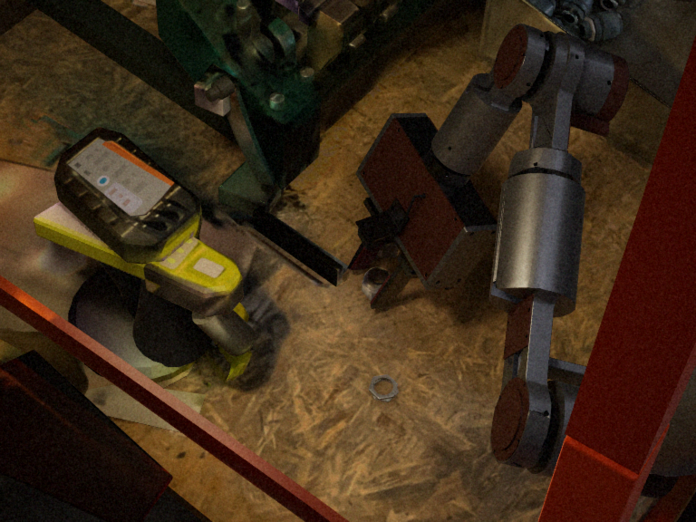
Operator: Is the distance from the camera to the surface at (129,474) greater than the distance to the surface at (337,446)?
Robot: Nope
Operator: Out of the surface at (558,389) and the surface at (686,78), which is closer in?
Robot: surface at (686,78)
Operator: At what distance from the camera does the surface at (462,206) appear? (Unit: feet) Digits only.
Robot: 4.7
